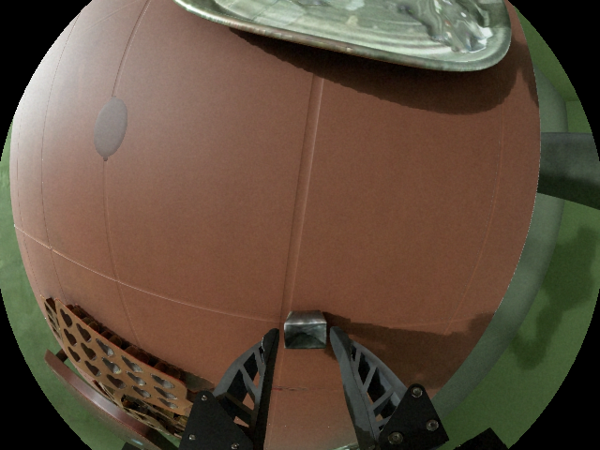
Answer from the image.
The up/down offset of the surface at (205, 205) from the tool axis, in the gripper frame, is 81 mm up.
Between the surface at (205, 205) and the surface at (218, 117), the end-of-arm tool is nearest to the surface at (205, 205).
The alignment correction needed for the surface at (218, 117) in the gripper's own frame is 48 mm to the left and 131 mm up.
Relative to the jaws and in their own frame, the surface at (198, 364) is 99 mm to the left, 67 mm down and 16 mm forward.
